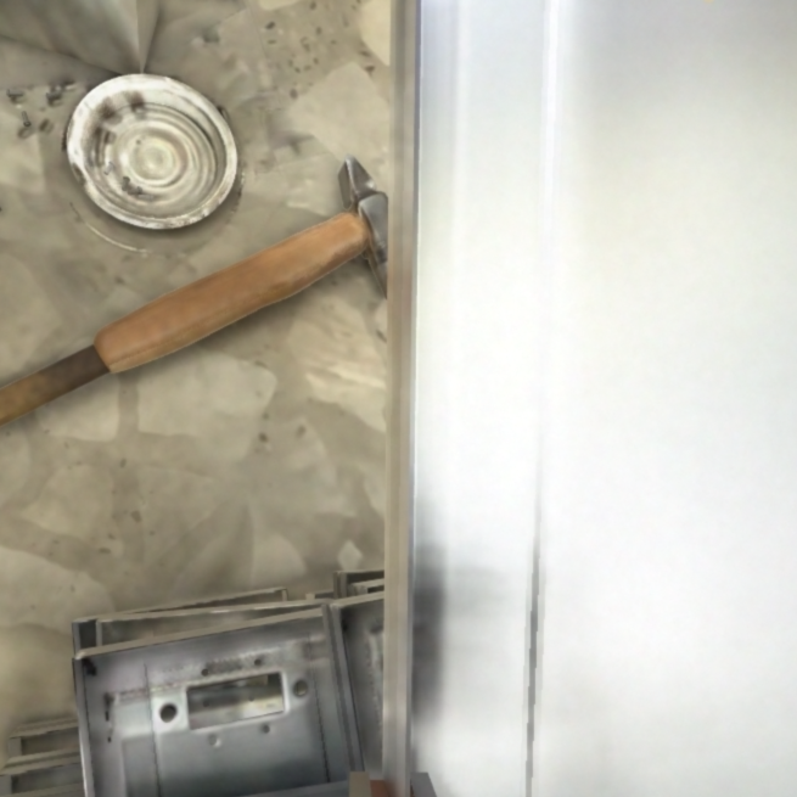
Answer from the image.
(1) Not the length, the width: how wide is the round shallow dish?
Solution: About 12.6 centimetres
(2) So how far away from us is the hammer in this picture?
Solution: About 45.4 centimetres
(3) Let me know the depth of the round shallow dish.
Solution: About 50.2 centimetres
